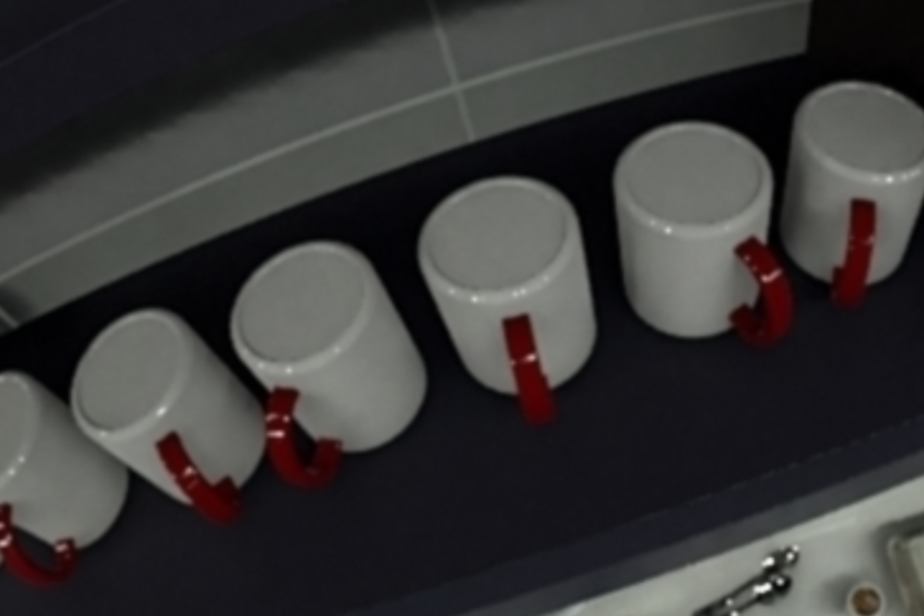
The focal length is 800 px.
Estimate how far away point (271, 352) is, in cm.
37.7
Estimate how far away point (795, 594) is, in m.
1.029
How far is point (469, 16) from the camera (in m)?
0.462
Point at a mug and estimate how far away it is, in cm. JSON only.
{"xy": [337, 360], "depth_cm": 37.4}
